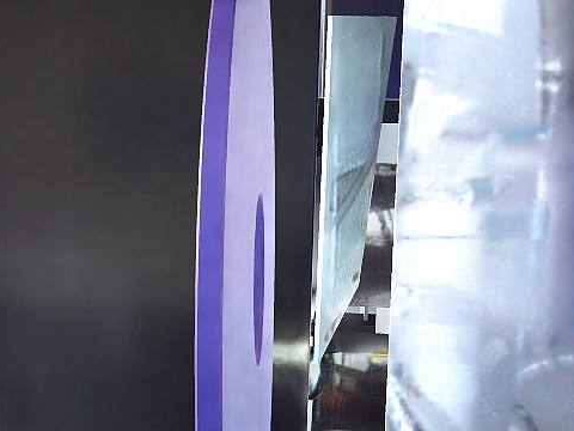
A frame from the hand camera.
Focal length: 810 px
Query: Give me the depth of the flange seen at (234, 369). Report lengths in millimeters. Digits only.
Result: 102
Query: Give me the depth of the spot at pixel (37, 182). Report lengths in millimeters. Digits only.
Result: 686
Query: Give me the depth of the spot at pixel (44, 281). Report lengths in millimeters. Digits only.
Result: 701
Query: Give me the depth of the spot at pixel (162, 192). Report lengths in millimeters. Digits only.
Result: 679
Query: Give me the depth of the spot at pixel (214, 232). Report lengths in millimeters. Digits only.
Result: 87
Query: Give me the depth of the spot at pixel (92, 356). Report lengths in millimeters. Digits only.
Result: 709
